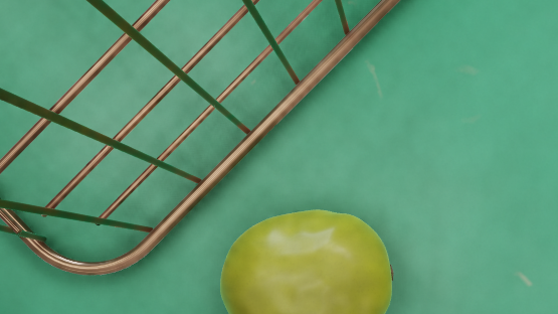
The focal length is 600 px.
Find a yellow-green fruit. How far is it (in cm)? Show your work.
Location: (346, 296)
Edge pixels: (222, 269), (392, 290)
Apparent span = √((392 - 222)² + (290 - 269)²) = 171 px
Actual span ≈ 5.2 cm
Depth = focal length × actual span / apparent span = 600 × 5.2 / 171 = 18.2 cm
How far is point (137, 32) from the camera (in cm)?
12.8
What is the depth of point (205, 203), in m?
0.22
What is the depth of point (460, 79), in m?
0.21
